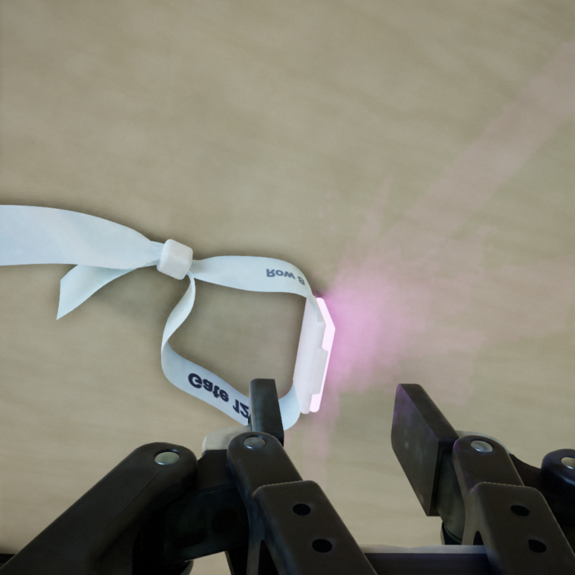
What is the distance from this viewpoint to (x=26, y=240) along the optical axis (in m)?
0.168

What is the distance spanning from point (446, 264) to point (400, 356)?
0.045m

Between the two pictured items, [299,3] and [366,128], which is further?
[366,128]

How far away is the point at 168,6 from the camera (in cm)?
15.8

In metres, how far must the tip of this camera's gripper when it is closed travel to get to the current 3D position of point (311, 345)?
0.035

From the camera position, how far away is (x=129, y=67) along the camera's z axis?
0.165 m

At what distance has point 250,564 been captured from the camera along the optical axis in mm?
97

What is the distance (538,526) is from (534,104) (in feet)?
0.488

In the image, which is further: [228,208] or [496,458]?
[228,208]

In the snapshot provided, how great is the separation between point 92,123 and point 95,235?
0.117ft

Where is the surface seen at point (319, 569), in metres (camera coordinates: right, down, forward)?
(0.005, 0.040, 0.075)

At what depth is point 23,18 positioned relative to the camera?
155mm

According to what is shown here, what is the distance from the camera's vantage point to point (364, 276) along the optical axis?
21.0cm

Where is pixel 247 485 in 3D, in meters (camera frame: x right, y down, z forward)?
(-0.007, 0.037, 0.102)

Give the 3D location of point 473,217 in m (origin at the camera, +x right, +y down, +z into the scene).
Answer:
(0.071, -0.027, 0.204)

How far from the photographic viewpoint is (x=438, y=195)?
0.649 feet

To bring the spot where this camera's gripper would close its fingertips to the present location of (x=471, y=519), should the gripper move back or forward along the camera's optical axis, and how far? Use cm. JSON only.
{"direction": "back", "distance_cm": 6.7}

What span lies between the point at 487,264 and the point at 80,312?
0.522ft

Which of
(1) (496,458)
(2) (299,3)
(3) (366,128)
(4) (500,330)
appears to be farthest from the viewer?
(4) (500,330)

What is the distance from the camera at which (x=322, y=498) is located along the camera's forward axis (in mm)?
91

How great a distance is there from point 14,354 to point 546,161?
0.697 ft

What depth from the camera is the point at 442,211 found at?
0.201 metres

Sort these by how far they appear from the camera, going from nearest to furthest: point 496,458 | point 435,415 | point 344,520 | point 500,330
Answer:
1. point 496,458
2. point 435,415
3. point 500,330
4. point 344,520

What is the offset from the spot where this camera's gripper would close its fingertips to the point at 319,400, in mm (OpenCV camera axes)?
(-2, 7, 40)

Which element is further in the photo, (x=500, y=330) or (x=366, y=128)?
(x=500, y=330)

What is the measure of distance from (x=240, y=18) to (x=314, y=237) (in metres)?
0.077

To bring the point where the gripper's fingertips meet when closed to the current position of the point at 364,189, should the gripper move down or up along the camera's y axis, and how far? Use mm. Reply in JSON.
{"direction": "up", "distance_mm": 72}
